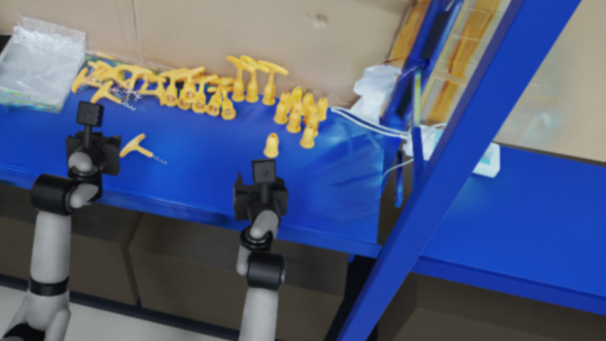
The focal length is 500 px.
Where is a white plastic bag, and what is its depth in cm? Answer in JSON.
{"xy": [378, 85], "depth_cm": 117.6}
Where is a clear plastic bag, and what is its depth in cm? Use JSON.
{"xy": [60, 57], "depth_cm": 127.8}
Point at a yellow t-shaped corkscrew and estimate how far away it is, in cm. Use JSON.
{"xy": [131, 145], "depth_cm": 112.0}
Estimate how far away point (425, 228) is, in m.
0.88
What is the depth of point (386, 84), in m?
1.16
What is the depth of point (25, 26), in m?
1.27
